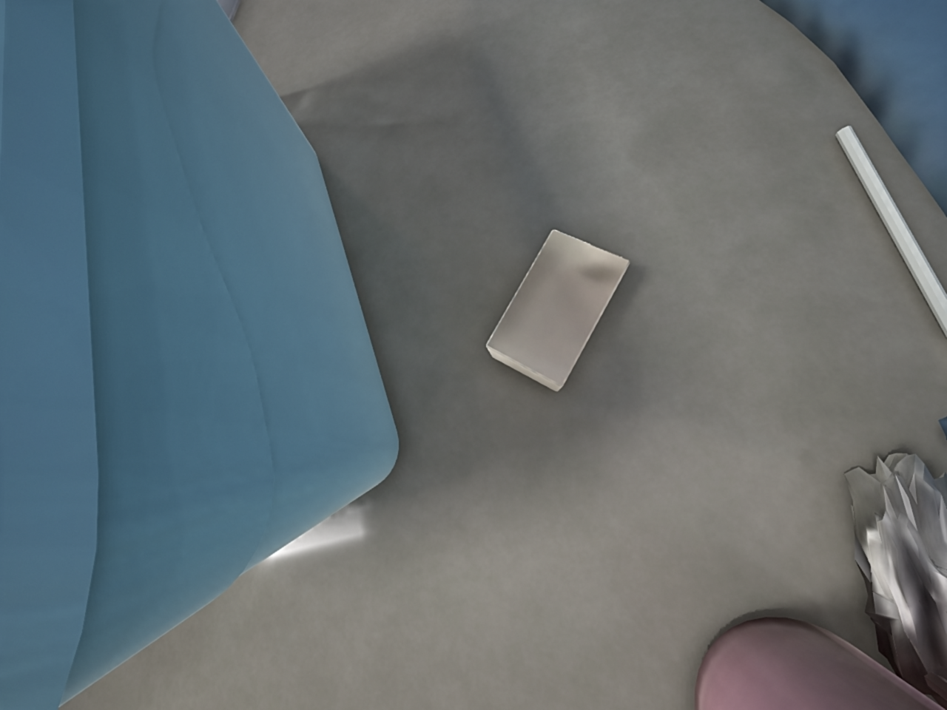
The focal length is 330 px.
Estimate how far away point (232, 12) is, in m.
0.296
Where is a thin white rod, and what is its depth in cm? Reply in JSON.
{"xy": [905, 246], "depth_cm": 16.3}
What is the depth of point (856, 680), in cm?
10.7
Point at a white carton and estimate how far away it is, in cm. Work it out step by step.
Position in the image: (578, 282)
Edges: (520, 372), (590, 244)
Size in the image = sqrt((590 - 520)^2 + (372 - 244)^2) = 146 px
Physical size: about 7.5 cm
Depth = focal length * physical size / size in the image = 330 * 7.5 / 146 = 17.0 cm
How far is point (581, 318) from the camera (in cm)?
16.1
